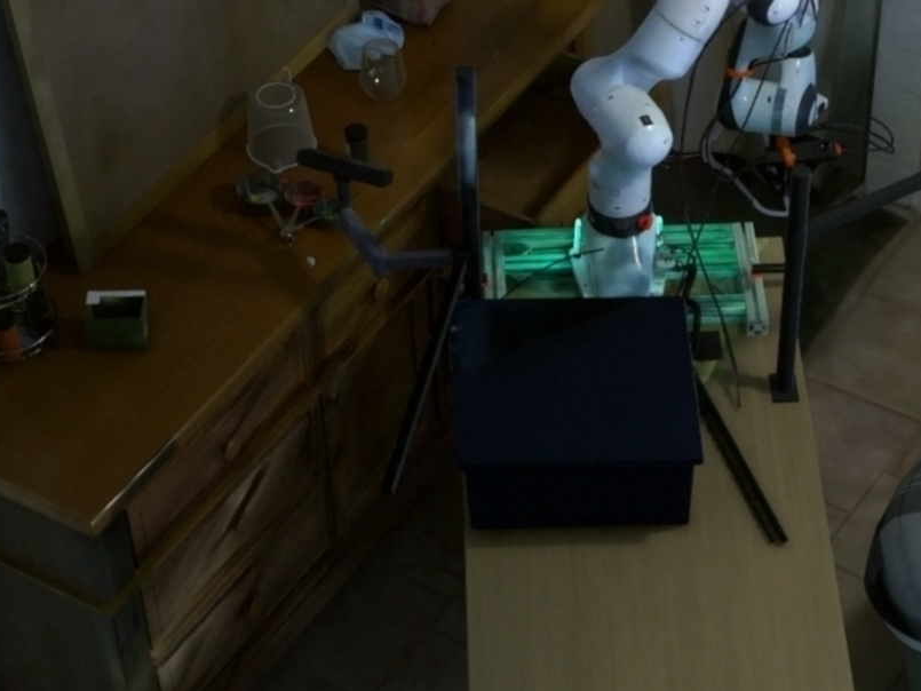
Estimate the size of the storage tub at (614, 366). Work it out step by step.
Physical size ≈ 40.6 cm
Opposite edges: (453, 414), (697, 409)
Size in pixels = √((697 - 453)² + (414 - 409)²) = 244 px
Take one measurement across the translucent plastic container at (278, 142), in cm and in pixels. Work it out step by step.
Physical size ≈ 16.3 cm
Opposite edges: (265, 82), (287, 167)
Size in pixels = √((287 - 265)² + (167 - 82)²) = 88 px
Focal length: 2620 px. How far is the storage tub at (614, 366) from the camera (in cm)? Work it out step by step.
Distance from the camera = focal length × physical size / size in pixels = 2620 × 40.6 / 244 = 436.0 cm
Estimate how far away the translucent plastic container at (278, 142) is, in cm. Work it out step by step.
Distance from the camera = focal length × physical size / size in pixels = 2620 × 16.3 / 88 = 485.3 cm
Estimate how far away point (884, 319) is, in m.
5.894
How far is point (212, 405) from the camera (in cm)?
451.7
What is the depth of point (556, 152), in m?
5.344
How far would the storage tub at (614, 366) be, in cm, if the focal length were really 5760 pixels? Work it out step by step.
Distance from the camera = focal length × physical size / size in pixels = 5760 × 40.6 / 244 = 958.4 cm
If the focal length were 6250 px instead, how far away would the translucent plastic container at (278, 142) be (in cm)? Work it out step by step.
Distance from the camera = focal length × physical size / size in pixels = 6250 × 16.3 / 88 = 1157.7 cm
